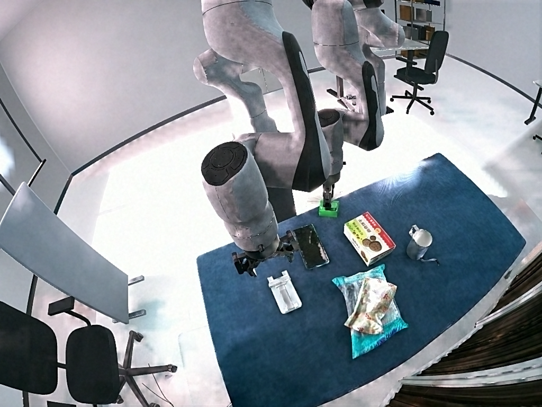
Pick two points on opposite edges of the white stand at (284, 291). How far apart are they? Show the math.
True size ≈ 6.5 cm
Opposite edges: (274, 296), (294, 287)
Apparent size = √((294 - 274)² + (296 - 287)²) = 22 px
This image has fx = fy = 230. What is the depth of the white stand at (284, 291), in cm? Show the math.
Depth = focal length × true size / apparent size = 230 × 6.5 / 22 = 68.0 cm
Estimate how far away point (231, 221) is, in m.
0.34
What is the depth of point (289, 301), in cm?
62.6
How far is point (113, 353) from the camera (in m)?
0.86
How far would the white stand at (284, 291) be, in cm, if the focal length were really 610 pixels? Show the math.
Depth = focal length × true size / apparent size = 610 × 6.5 / 22 = 180.2 cm
